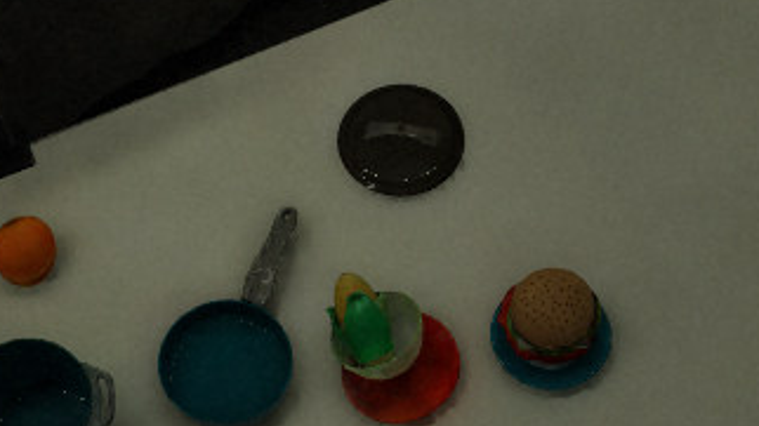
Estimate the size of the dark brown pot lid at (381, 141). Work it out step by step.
Actual span ≈ 11.2 cm
Endpoints: (337, 141), (463, 141)
Span in pixels = 463 - 337 = 126 px
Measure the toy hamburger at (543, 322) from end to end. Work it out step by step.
Actual span ≈ 8.0 cm
Endpoints: (511, 344), (591, 291)
Span in pixels = √((591 - 511)² + (344 - 291)²) = 96 px
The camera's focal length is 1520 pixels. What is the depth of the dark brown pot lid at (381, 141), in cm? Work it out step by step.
Distance = focal length × actual span / span in pixels = 1520 × 11.2 / 126 = 135.1 cm
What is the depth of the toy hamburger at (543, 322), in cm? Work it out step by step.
Distance = focal length × actual span / span in pixels = 1520 × 8.0 / 96 = 126.7 cm
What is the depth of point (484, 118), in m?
1.37
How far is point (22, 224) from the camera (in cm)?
133.0
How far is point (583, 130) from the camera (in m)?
1.35
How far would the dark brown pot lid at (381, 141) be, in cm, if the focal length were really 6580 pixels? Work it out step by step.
Distance = focal length × actual span / span in pixels = 6580 × 11.2 / 126 = 584.9 cm
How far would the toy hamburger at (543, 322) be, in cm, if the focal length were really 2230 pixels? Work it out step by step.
Distance = focal length × actual span / span in pixels = 2230 × 8.0 / 96 = 185.8 cm
